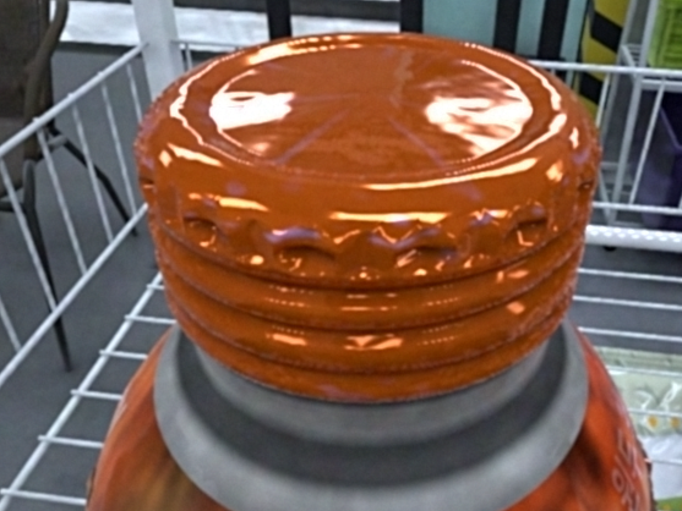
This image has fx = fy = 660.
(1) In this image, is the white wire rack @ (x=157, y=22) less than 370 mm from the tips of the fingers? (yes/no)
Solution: Yes
